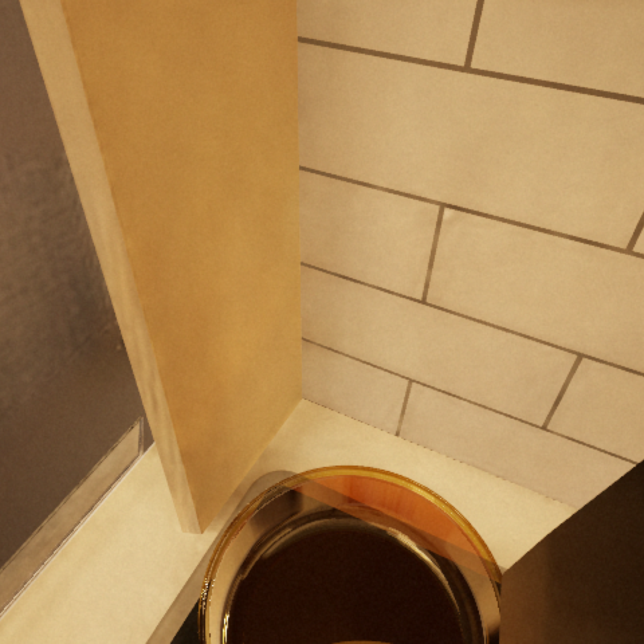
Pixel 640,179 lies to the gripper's right.
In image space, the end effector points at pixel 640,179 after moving up.
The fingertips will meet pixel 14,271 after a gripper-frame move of sixteen centimetres to the left, four centimetres up and twenty-six centimetres forward.
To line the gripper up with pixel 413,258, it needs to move four centimetres to the right.
